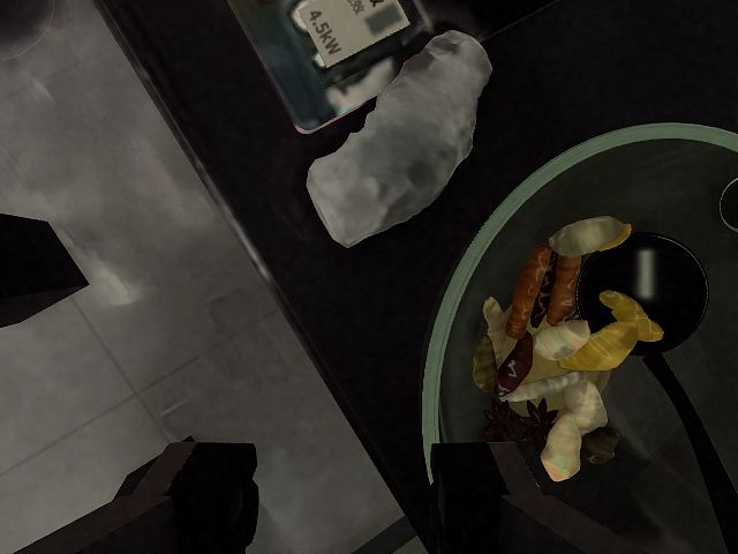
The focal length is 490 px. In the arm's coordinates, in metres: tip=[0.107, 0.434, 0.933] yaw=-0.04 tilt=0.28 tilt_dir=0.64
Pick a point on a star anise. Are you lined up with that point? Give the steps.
Star anise: pixel (536, 431)
Where the gripper would land: (264, 277)
Gap right in the picture ≈ 0.125 m
Gap up in the picture ≈ -0.049 m
Picture right, in the arm's axes = (cos(yaw), sin(yaw)) = (cos(-0.04), sin(-0.04)) = (0.999, -0.040)
Picture up, in the arm's axes = (-sin(yaw), cos(yaw)) = (0.040, 0.999)
Move = gap right · picture right + gap up · picture up = 0.125 · (0.999, -0.040) + (-0.049) · (0.040, 0.999) = (0.123, -0.054) m
Target = tip + move = (0.107, 0.434) + (0.123, -0.054) = (0.230, 0.380) m
Distance to move = √(0.123² + (-0.054)²) = 0.134 m
Lined up (within 0.02 m)? 0.134 ≥ 0.02, so no
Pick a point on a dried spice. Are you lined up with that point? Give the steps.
Dried spice: pixel (484, 349)
Where the gripper would land: (264, 277)
Gap right in the picture ≈ 0.094 m
Gap up in the picture ≈ -0.005 m
Picture right, in the arm's axes = (cos(yaw), sin(yaw)) = (cos(-0.04), sin(-0.04)) = (0.999, -0.040)
Picture up, in the arm's axes = (-sin(yaw), cos(yaw)) = (0.040, 0.999)
Move = gap right · picture right + gap up · picture up = 0.094 · (0.999, -0.040) + (-0.005) · (0.040, 0.999) = (0.094, -0.009) m
Target = tip + move = (0.107, 0.434) + (0.094, -0.009) = (0.201, 0.425) m
Distance to move = √(0.094² + (-0.009)²) = 0.094 m
Lined up (within 0.02 m)? 0.094 ≥ 0.02, so no
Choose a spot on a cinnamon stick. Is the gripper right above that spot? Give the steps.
Cinnamon stick: pixel (566, 286)
Where the gripper would land: (264, 277)
Gap right in the picture ≈ 0.136 m
Gap up in the picture ≈ 0.025 m
Picture right, in the arm's axes = (cos(yaw), sin(yaw)) = (cos(-0.04), sin(-0.04)) = (0.999, -0.040)
Picture up, in the arm's axes = (-sin(yaw), cos(yaw)) = (0.040, 0.999)
Move = gap right · picture right + gap up · picture up = 0.136 · (0.999, -0.040) + 0.025 · (0.040, 0.999) = (0.137, 0.020) m
Target = tip + move = (0.107, 0.434) + (0.137, 0.020) = (0.244, 0.454) m
Distance to move = √(0.137² + 0.020²) = 0.138 m
Lined up (within 0.02 m)? 0.138 ≥ 0.02, so no
